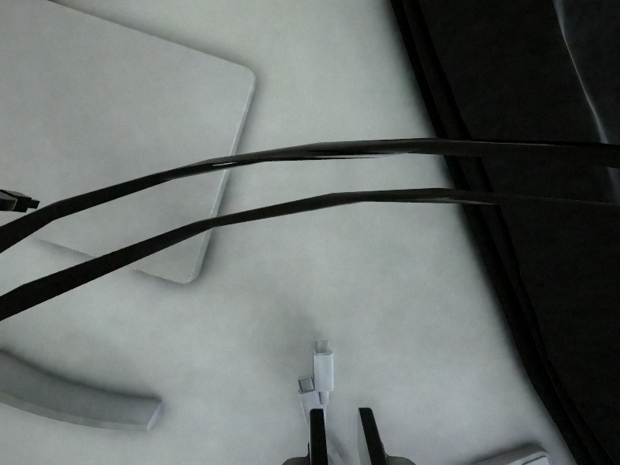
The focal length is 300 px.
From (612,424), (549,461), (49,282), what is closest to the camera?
(49,282)

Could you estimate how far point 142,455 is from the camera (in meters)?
0.173

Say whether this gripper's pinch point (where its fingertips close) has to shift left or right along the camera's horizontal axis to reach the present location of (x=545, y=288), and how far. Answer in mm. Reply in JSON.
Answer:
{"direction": "right", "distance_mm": 96}

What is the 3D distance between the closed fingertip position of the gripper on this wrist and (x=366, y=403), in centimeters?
3.1

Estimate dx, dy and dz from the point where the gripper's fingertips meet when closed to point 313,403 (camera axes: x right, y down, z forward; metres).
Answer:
(-0.013, -0.001, 0.017)

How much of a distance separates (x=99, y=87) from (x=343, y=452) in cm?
24.2

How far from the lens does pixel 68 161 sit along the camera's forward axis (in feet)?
0.510

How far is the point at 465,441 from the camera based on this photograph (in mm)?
174

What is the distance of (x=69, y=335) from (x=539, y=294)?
0.819 ft

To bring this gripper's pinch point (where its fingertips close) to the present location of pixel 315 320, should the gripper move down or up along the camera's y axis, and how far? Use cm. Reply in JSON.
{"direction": "up", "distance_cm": 4.6}

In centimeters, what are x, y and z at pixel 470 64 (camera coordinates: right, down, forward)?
(7.0, -7.3, 13.0)

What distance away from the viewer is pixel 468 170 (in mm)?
148

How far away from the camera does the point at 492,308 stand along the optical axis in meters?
0.170

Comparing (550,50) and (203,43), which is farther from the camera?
(203,43)

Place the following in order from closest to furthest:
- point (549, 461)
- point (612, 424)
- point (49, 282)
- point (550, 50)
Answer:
point (49, 282), point (550, 50), point (612, 424), point (549, 461)

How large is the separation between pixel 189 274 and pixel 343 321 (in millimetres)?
88

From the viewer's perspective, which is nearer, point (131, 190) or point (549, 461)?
point (131, 190)

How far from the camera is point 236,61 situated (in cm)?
16.2

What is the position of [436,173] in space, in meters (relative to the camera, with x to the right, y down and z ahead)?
(0.070, -0.033, 0.166)

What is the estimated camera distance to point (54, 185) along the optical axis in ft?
0.510

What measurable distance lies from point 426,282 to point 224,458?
15.5cm

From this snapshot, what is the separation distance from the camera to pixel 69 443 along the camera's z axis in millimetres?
173

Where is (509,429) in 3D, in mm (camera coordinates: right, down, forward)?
(117, 115, 174)

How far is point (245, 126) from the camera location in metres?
0.164

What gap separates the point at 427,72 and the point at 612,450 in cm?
20.0

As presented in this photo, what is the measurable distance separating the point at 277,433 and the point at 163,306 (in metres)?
0.099

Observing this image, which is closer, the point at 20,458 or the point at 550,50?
the point at 550,50
